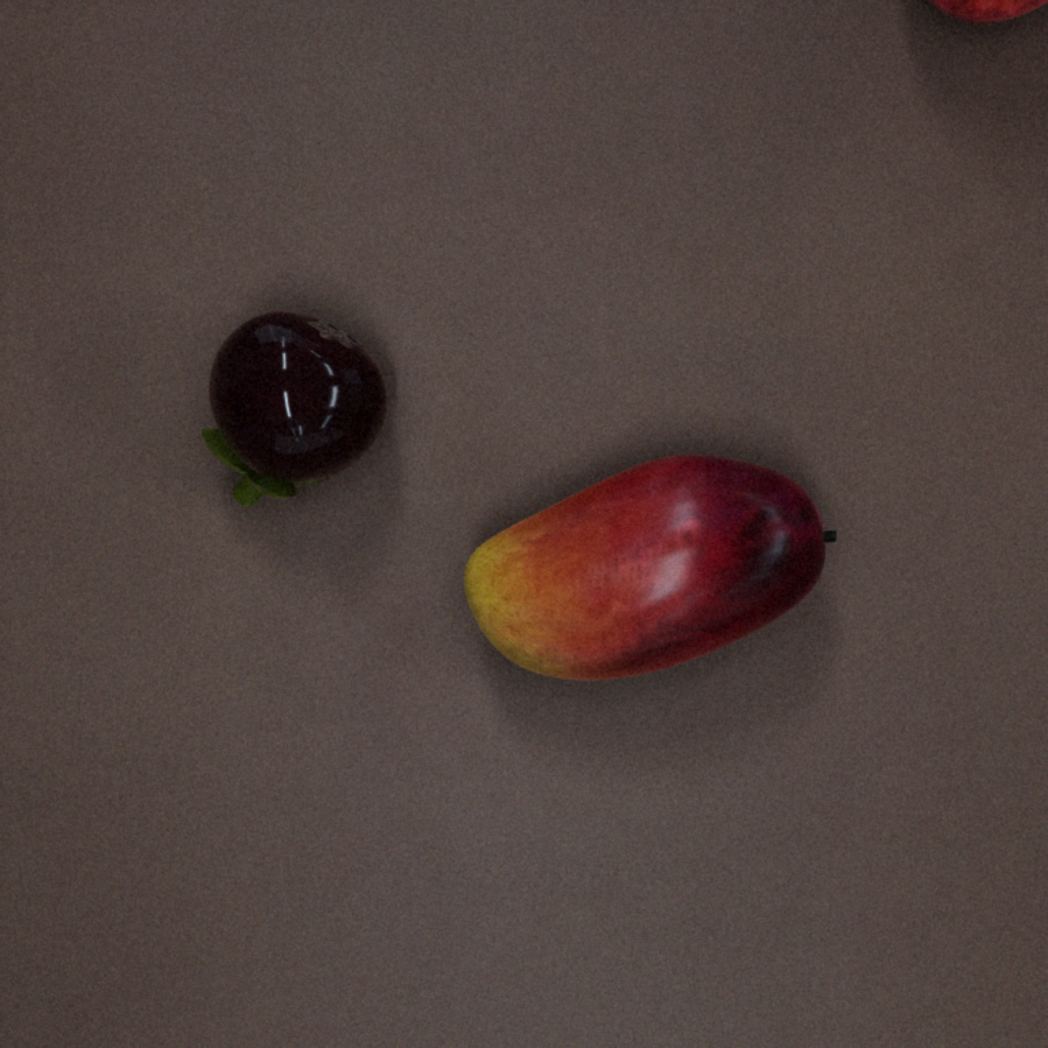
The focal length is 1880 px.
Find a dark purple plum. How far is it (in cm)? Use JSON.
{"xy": [311, 427], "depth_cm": 63.1}
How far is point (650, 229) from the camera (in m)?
0.686
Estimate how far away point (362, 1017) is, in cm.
65.7
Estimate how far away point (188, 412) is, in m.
0.687
